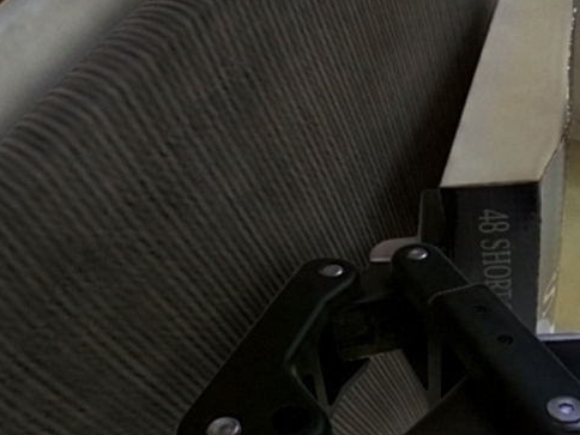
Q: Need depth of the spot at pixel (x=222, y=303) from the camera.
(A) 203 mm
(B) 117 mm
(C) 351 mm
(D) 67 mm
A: B
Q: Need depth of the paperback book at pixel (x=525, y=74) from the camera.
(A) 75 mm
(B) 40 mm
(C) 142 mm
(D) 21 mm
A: C
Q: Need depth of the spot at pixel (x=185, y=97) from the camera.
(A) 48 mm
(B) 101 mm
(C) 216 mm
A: B
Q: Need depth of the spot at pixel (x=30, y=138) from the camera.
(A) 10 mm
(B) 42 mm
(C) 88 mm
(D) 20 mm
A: C
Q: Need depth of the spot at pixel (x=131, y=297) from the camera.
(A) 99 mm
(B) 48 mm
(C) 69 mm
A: A
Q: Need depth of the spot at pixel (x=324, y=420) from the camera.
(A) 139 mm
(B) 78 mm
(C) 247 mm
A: B
